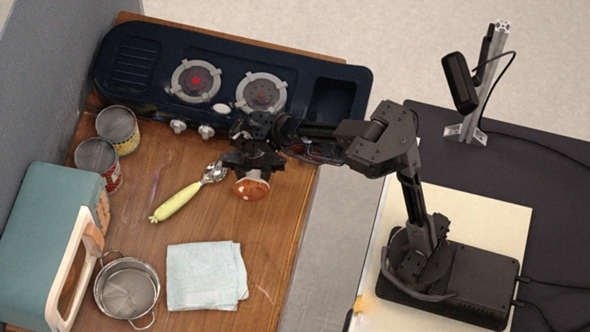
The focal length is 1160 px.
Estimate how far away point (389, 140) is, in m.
1.483
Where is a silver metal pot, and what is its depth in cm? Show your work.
Pixel: (116, 289)
Edge pixels: (115, 319), (140, 259)
Apparent span = √((140 - 115)² + (319 - 259)²) = 65 px
Physical span ≈ 10.1 cm
Depth = focal length · physical span / apparent span = 1160 · 10.1 / 65 = 180.2 cm
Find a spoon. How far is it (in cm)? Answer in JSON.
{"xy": [181, 198], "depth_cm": 185.5}
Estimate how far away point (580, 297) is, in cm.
182.3
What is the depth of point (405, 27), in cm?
282.2
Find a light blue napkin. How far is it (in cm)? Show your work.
Pixel: (222, 287)
Edge pixels: (166, 276), (246, 275)
Apparent span = √((246 - 166)² + (276 - 275)²) = 80 px
Physical span ≈ 12.4 cm
Depth = focal length · physical span / apparent span = 1160 · 12.4 / 80 = 179.8 cm
